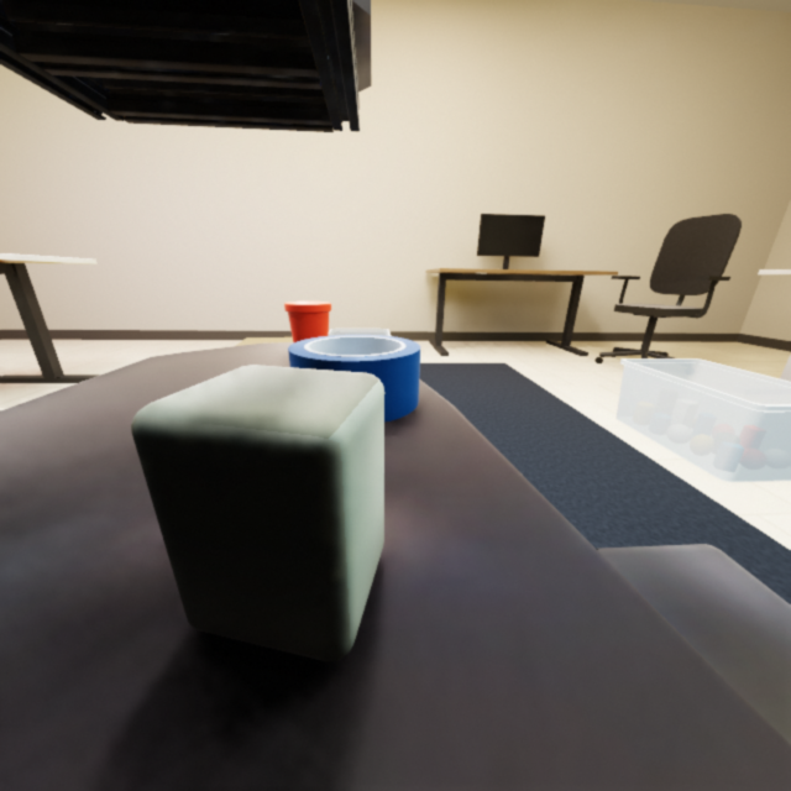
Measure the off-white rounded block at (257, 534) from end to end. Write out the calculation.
Physical span ≈ 7.5 cm
Opposite edges: (257, 364), (257, 644)
Span in pixels = 644 − 364 = 280 px
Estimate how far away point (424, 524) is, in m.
0.135
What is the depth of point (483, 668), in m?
0.086
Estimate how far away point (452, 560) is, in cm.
11.9
